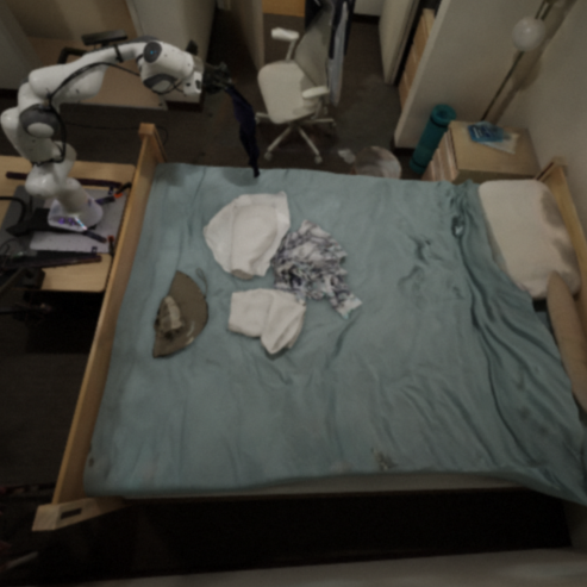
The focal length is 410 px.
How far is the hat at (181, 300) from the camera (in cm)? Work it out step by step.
Physical size ~ 33.4 cm
Edges: (179, 349), (183, 272)
Size in the image = sqrt((183 - 179)**2 + (349 - 272)**2) = 77 px
Distance = focal length * physical size / size in the image = 410 * 33.4 / 77 = 177.8 cm
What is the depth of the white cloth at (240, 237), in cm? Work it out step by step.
Physical size ~ 37.2 cm
Edges: (206, 241), (286, 232)
Size in the image = sqrt((286 - 206)**2 + (241 - 232)**2) = 81 px
Distance = focal length * physical size / size in the image = 410 * 37.2 / 81 = 188.3 cm
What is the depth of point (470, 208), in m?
2.125
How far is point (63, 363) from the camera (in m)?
2.317
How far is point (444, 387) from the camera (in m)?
1.747
